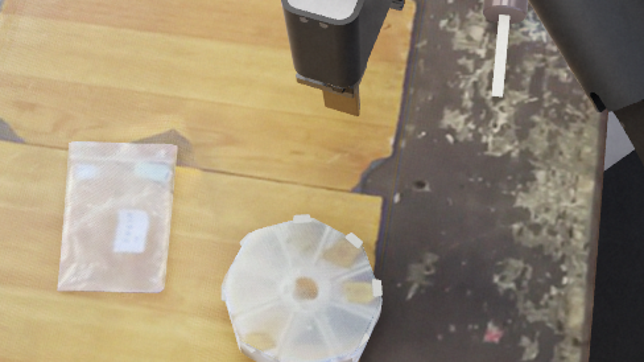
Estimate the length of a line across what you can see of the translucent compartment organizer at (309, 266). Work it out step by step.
Real size ≈ 10.0 cm
Opposite edges: (221, 288), (381, 288)
Size in pixels = 381 - 221 = 160 px
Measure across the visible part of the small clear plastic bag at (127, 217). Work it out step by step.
Real size ≈ 7.3 cm
Opposite edges: (64, 213), (171, 221)
Size in pixels = sqrt((171 - 64)^2 + (221 - 213)^2) = 107 px
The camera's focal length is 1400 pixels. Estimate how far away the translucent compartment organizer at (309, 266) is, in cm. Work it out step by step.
Depth = focal length * real size / size in pixels = 1400 * 10.0 / 160 = 87.5 cm
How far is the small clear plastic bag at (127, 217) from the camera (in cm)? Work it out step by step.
Depth = focal length * real size / size in pixels = 1400 * 7.3 / 107 = 95.5 cm
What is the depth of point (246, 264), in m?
0.89
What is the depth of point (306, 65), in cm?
82.6
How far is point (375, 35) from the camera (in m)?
0.84
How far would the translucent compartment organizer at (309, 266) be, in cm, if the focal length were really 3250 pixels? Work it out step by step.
Depth = focal length * real size / size in pixels = 3250 * 10.0 / 160 = 203.1 cm
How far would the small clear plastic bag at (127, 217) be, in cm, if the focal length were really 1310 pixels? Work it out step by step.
Depth = focal length * real size / size in pixels = 1310 * 7.3 / 107 = 89.4 cm
